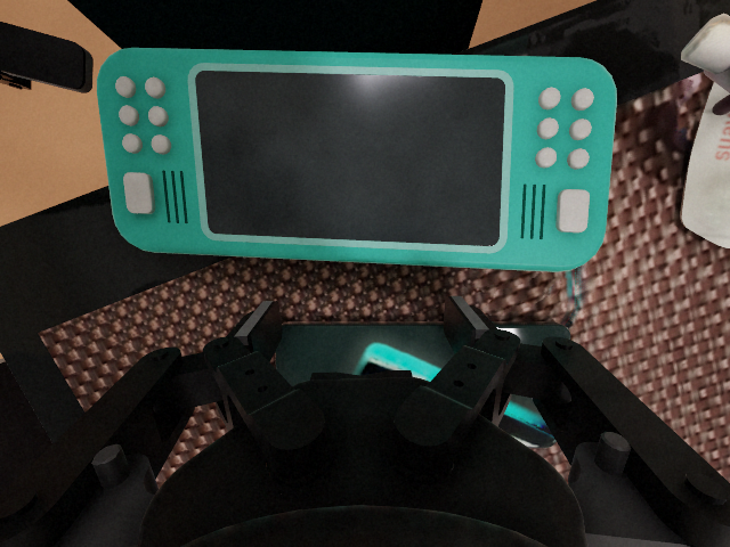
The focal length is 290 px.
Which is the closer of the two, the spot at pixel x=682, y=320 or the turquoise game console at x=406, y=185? the turquoise game console at x=406, y=185
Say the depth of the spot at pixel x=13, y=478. approx. 0.211 m
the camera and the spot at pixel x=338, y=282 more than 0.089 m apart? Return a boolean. true
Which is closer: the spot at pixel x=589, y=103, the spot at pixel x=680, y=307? the spot at pixel x=589, y=103
